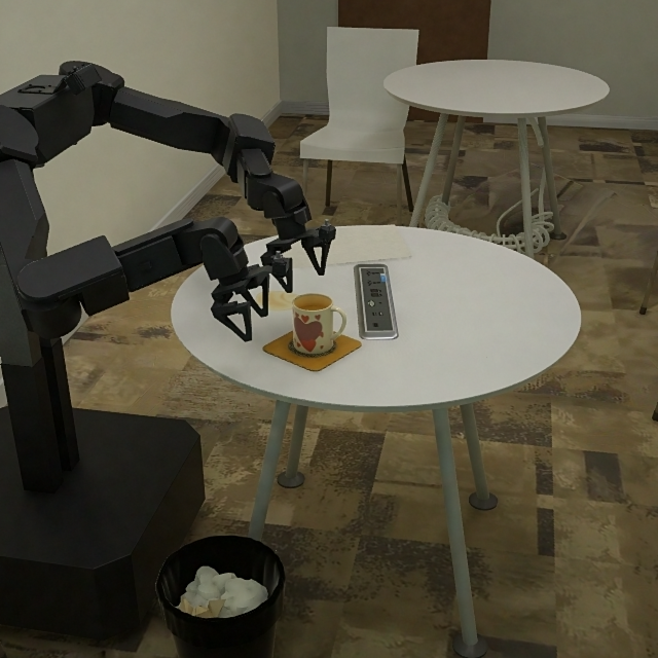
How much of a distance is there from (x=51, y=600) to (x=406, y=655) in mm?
804

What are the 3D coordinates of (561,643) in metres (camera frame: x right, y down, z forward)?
(0.532, 0.717, 2.239)

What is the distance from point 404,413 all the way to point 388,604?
33.68 inches

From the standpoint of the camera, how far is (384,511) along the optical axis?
2.670 metres

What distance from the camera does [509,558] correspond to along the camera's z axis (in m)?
2.496

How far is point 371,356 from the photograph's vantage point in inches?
76.78

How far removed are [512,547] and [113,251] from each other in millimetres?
1409

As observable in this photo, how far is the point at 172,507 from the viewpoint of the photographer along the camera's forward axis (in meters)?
2.407

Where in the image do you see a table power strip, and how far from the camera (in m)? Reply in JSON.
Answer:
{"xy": [382, 313], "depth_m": 2.112}

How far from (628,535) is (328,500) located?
804 mm

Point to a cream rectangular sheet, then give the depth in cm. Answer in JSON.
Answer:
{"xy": [379, 233], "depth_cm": 252.1}

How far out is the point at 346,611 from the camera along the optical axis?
233.4 cm

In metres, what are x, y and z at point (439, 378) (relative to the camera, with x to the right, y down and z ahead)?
(0.211, 0.095, 1.869)

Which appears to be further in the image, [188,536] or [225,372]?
[188,536]

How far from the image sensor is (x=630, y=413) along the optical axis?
10.168 feet

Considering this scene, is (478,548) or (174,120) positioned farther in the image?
(478,548)

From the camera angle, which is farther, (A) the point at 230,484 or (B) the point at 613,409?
(B) the point at 613,409

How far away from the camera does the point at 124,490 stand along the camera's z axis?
236.4cm

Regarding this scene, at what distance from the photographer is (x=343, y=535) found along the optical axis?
8.475ft
